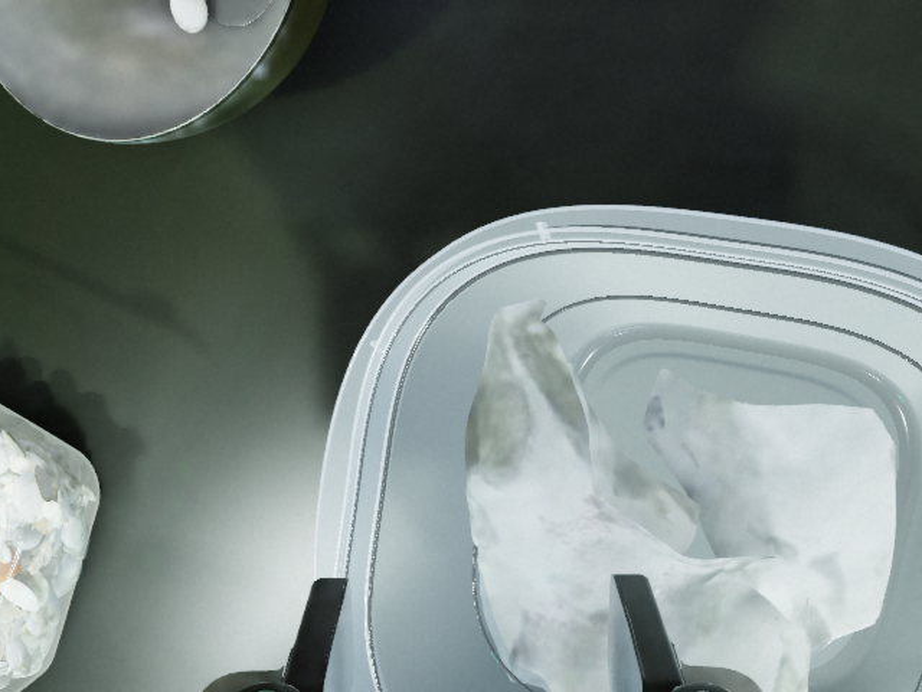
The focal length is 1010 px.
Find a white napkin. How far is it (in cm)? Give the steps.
Position in the image: (813, 522)
Edges: (465, 495), (895, 495)
Apparent size = 895 - 465 = 430 px
True size ~ 11.4 cm
Distance from the camera = focal length * true size / apparent size = 1010 * 11.4 / 430 = 26.8 cm
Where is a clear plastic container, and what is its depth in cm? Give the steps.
Position in the image: (29, 590)
Edges: (4, 406), (34, 680)
Apparent size = sqrt((34 - 4)**2 + (680 - 406)**2) = 276 px
True size ~ 10.1 cm
Distance from the camera = focal length * true size / apparent size = 1010 * 10.1 / 276 = 37.0 cm
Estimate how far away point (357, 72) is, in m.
0.33
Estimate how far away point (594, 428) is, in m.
0.25
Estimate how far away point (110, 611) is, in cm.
37.5
